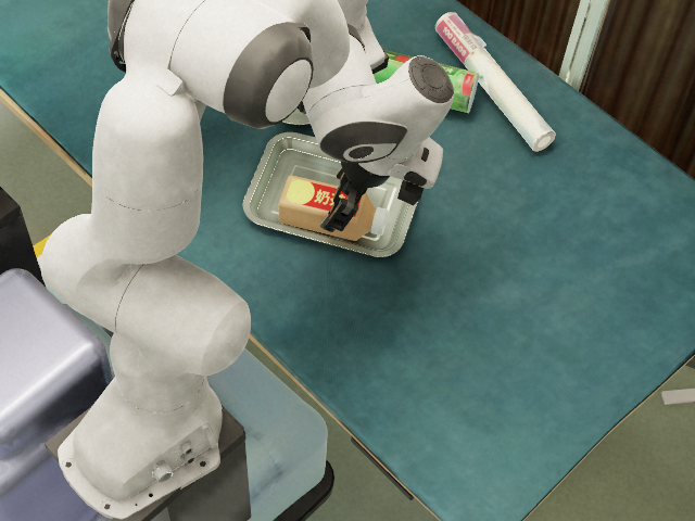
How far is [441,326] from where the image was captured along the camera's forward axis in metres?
1.82

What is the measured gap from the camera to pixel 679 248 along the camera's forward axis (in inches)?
74.87

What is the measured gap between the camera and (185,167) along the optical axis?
1230 mm

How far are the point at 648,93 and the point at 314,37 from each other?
0.92m

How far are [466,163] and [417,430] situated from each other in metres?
0.46

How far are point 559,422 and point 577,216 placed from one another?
34.7 cm

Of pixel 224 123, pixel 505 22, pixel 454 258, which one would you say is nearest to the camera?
pixel 454 258

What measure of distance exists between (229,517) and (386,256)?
0.47m

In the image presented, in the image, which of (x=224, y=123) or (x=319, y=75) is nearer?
(x=319, y=75)

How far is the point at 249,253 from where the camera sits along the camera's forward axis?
1871 mm

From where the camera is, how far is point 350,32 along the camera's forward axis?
5.267 ft

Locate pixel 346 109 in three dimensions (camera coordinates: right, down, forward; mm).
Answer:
(-1, -185, 1558)

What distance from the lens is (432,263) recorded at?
1.87 metres

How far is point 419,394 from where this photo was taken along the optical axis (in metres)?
1.76

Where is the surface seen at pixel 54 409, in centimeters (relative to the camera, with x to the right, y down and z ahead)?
(-40.0, 20.4, 174.0)

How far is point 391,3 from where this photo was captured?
214.7 cm

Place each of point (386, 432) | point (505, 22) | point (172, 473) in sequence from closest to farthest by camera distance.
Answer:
point (172, 473), point (386, 432), point (505, 22)

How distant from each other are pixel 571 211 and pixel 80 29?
851 millimetres

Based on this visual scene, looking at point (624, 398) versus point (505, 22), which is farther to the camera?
point (505, 22)

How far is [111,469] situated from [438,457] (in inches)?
17.03

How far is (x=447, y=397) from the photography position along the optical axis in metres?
1.76

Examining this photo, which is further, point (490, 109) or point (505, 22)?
point (505, 22)

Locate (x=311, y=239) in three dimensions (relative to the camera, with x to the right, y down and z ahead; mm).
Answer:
(-53, -31, 1867)
